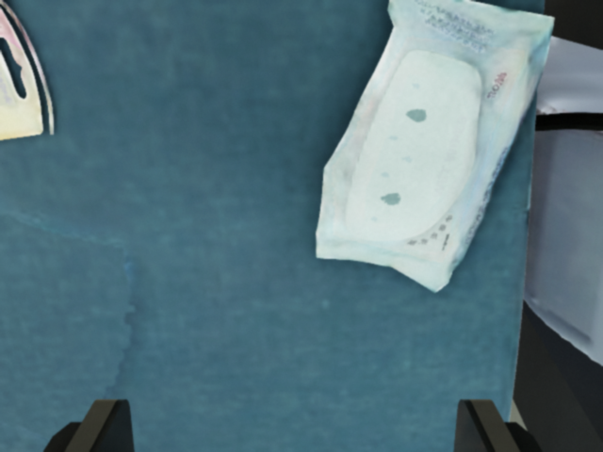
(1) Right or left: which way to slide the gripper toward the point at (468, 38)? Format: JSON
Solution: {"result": "right"}
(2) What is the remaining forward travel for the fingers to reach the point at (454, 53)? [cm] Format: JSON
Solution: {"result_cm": 25.7}
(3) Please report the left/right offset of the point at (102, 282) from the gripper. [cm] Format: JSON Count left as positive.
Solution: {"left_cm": 16.2}
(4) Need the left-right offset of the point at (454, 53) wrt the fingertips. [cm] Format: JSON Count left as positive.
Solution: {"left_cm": -9.8}
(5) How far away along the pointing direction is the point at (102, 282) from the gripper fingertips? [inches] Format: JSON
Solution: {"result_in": 12.6}
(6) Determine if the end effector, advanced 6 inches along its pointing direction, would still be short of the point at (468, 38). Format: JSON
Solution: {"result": true}
